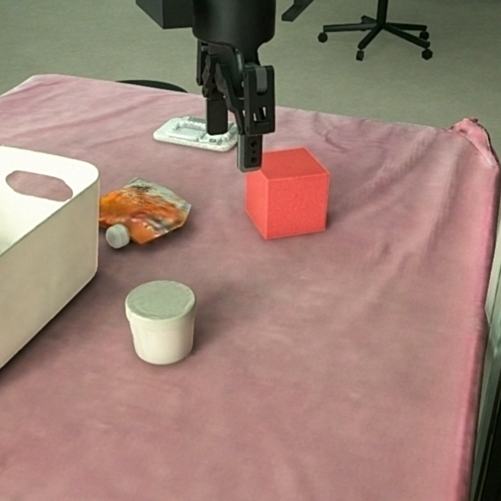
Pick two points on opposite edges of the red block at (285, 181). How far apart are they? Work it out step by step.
True size ≈ 9.6 cm
Edges: (282, 149), (292, 235)
Size in pixels = √((292 - 282)² + (235 - 149)²) = 87 px
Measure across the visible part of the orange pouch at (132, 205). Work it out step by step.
True size ≈ 8.8 cm
Edges: (106, 194), (179, 226)
Size in pixels = √((179 - 106)² + (226 - 194)²) = 80 px
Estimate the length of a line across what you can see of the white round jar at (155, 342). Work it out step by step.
True size ≈ 4.7 cm
Edges: (134, 344), (192, 339)
Size in pixels = √((192 - 134)² + (344 - 339)²) = 58 px
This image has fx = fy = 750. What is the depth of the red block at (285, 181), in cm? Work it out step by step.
Distance from the camera = focal length · true size / size in pixels = 750 · 9.6 / 87 = 82.8 cm
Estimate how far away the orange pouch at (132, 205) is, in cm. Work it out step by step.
Distance from the camera = focal length · true size / size in pixels = 750 · 8.8 / 80 = 82.5 cm
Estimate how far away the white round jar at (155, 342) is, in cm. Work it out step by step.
Distance from the camera = focal length · true size / size in pixels = 750 · 4.7 / 58 = 60.8 cm
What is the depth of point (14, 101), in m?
1.115
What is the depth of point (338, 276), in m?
0.733
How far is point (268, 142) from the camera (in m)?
1.019
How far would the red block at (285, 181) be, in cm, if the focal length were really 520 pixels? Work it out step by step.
Distance from the camera = focal length · true size / size in pixels = 520 · 9.6 / 87 = 57.4 cm
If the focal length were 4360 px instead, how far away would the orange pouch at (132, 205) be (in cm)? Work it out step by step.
Distance from the camera = focal length · true size / size in pixels = 4360 · 8.8 / 80 = 479.6 cm
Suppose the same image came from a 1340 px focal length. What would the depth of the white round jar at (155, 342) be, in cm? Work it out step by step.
Distance from the camera = focal length · true size / size in pixels = 1340 · 4.7 / 58 = 108.6 cm
